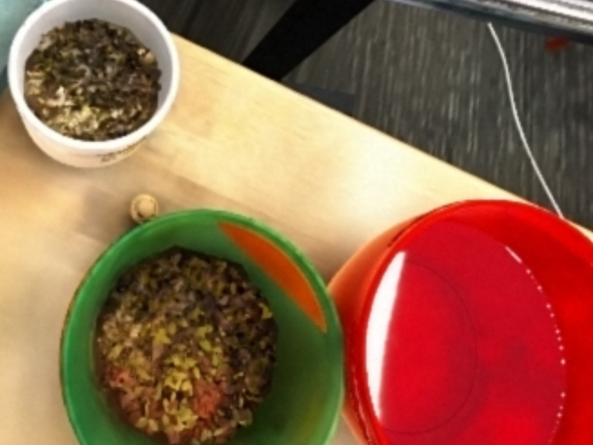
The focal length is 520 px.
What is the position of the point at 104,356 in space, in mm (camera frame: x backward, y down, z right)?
(-237, 61, -89)

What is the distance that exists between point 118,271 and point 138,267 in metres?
0.01

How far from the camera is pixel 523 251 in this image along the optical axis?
31.3cm

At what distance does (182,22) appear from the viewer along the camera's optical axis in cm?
132.1

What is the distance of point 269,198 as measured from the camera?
12.29 inches

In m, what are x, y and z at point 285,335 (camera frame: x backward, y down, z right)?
(-0.278, 0.053, -0.010)

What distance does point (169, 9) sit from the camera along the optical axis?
4.300 feet

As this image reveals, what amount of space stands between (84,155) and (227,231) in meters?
0.08

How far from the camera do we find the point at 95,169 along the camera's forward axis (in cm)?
27.2

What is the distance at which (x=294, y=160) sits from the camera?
0.32 metres

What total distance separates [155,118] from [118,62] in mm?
38

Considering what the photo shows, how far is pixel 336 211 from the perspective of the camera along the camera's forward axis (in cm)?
32.8

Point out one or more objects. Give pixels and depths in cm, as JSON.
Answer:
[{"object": "red container", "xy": [563, 362], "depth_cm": 32.2}, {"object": "small white bowl", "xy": [104, 151], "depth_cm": 22.7}]

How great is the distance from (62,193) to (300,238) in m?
0.14

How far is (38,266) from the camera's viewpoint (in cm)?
25.6
